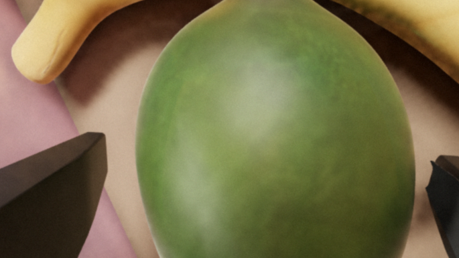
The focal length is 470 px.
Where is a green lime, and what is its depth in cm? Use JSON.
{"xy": [265, 187], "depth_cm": 7.3}
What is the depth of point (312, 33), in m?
0.081
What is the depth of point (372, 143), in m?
0.077
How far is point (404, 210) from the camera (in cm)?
8.4
